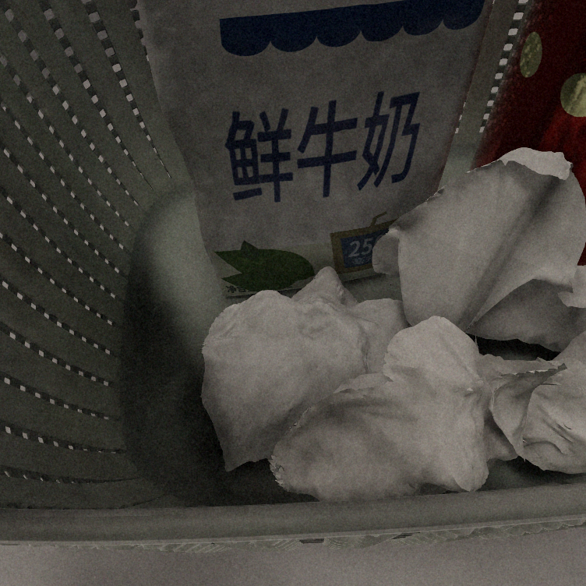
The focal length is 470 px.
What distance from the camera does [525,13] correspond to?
155 mm

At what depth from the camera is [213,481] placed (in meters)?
0.127

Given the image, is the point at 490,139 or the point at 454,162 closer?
the point at 490,139

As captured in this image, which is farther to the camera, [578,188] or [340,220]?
[340,220]

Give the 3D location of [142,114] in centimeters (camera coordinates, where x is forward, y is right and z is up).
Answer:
(16.0, -5.2, 6.1)

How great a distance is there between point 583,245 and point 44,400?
0.125 meters

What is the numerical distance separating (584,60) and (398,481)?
0.096 meters

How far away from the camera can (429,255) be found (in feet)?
0.351

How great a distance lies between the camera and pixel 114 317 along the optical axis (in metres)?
0.145

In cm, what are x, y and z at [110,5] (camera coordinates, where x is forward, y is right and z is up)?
(13.5, -5.3, 8.3)

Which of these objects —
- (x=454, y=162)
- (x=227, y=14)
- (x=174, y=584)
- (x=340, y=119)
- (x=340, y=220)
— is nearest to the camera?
(x=227, y=14)

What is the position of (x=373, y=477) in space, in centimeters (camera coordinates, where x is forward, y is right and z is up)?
(8.2, 1.4, -3.3)

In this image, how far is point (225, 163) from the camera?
0.361ft

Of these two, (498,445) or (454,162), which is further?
(454,162)

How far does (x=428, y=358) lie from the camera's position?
0.083 meters

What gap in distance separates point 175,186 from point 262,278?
60 mm

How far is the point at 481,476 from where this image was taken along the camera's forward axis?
0.270 feet

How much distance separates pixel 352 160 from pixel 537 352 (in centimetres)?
8.3

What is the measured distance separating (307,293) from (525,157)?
2.76 inches

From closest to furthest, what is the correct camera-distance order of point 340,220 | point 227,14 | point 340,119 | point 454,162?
1. point 227,14
2. point 340,119
3. point 340,220
4. point 454,162

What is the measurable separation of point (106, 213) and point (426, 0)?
4.44 inches

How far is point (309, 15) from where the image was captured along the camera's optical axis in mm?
86

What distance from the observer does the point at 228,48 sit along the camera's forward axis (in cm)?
8.8
